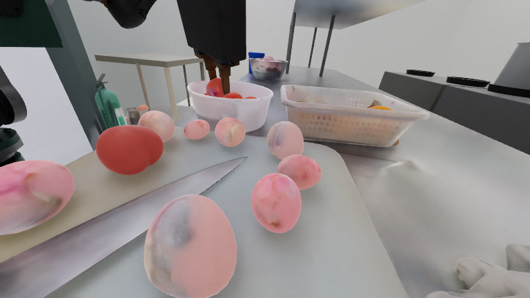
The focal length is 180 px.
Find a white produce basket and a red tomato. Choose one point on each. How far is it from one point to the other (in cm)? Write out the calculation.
White produce basket: at (332, 110), depth: about 31.2 cm
Red tomato: at (137, 154), depth: about 18.0 cm
Gap across the image: about 25.6 cm
Depth gap = 31.2 - 18.0 = 13.2 cm
Straight-line distance = sqrt(gap across the image^2 + depth gap^2) = sqrt(25.6^2 + 13.2^2) = 28.8 cm
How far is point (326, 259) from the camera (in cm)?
13.6
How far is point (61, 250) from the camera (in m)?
0.119
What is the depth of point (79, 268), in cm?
11.0
